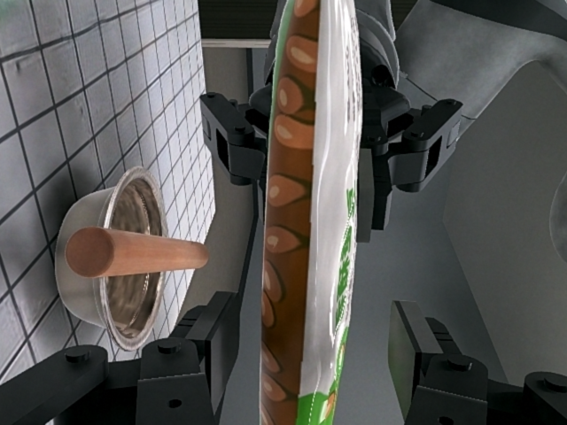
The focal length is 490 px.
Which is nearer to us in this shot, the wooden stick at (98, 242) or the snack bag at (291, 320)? snack bag
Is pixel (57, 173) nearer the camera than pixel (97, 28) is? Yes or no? Yes.
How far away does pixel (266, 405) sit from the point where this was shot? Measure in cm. 14.6
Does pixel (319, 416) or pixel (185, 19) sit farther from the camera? pixel (185, 19)
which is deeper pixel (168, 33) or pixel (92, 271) pixel (168, 33)
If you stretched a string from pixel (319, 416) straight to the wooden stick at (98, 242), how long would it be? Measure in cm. 15.3
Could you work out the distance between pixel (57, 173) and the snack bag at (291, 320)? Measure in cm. 26.3
